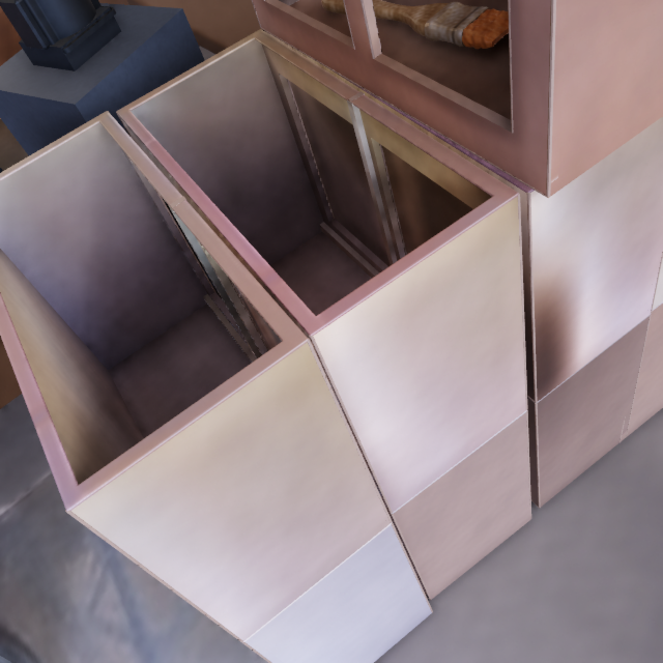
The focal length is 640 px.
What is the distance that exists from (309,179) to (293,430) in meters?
0.304

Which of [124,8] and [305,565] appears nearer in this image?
[305,565]

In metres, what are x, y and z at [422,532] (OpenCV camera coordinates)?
(0.067, 0.150, 0.474)

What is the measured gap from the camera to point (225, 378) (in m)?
0.520

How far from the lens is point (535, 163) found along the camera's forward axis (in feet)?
0.935

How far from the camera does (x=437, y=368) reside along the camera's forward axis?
0.351 m

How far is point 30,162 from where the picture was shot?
428mm

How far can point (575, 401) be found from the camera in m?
0.489

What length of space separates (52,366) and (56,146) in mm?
162

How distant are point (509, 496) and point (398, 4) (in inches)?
14.98

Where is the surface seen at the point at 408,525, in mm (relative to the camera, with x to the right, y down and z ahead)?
(55, 138, 453)

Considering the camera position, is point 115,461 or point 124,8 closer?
point 115,461

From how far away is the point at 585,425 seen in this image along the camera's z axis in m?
0.535

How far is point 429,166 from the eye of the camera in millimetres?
348

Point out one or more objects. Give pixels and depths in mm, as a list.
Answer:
- brush (426, 19): 377 mm

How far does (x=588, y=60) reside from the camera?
0.251 m

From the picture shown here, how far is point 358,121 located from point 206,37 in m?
0.501

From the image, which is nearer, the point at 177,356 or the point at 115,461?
the point at 115,461
